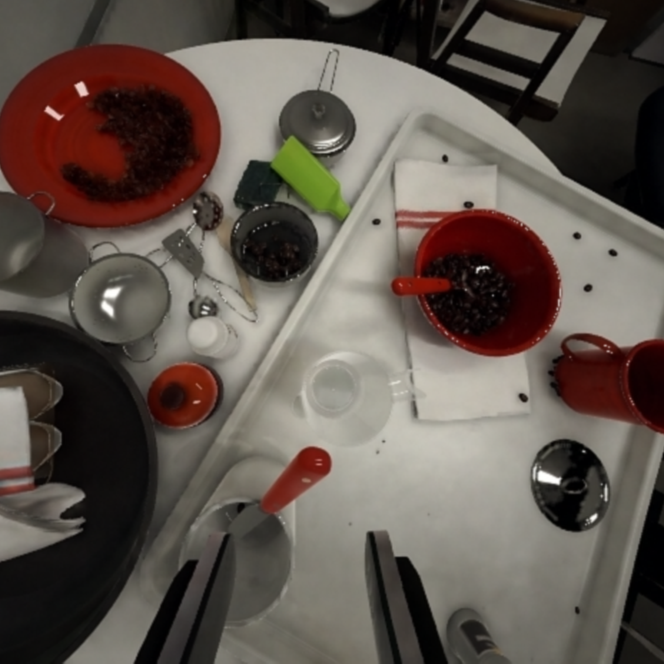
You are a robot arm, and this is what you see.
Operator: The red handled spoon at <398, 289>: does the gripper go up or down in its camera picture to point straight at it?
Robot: up
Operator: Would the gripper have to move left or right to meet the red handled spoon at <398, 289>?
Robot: right
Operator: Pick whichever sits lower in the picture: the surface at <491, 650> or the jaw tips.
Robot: the surface at <491, 650>
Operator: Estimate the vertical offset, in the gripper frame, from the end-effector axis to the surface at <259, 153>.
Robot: up 8.9 inches
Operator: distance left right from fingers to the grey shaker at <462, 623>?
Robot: right 6.0 inches
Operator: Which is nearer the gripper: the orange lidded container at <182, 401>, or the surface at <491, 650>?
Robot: the orange lidded container at <182, 401>
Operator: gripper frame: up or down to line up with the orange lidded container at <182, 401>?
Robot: down
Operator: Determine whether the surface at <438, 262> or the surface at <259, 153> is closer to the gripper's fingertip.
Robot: the surface at <438, 262>
